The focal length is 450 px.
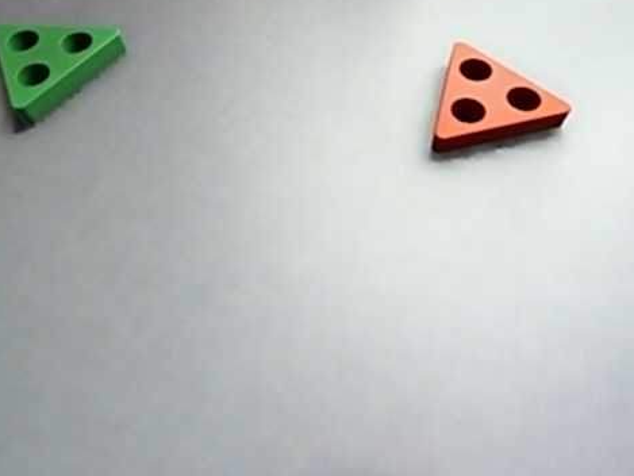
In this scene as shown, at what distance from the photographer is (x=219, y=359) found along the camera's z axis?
12.9 centimetres

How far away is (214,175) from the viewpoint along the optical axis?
16.6 centimetres

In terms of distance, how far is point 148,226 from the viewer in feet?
0.508

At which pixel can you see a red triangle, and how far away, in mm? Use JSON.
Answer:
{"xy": [465, 93], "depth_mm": 171}

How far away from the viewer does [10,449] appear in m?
0.118

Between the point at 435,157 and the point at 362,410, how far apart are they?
0.095 metres

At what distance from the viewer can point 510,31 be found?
202mm

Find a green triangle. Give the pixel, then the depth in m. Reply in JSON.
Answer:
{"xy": [54, 50], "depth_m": 0.190}

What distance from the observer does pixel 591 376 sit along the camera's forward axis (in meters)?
0.122

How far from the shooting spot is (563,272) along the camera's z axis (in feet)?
0.459

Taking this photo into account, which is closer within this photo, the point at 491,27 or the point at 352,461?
the point at 352,461

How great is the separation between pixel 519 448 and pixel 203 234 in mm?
115

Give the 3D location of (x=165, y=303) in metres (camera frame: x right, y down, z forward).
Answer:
(-0.046, 0.022, 0.139)

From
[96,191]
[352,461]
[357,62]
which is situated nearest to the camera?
[352,461]

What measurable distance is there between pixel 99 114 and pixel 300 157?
8.2 centimetres

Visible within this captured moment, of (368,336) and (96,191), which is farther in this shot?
(96,191)

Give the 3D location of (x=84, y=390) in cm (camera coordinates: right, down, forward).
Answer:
(-6.6, 4.5, 12.6)

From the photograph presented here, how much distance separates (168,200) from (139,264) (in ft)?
0.084

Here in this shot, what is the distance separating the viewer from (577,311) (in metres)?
0.133
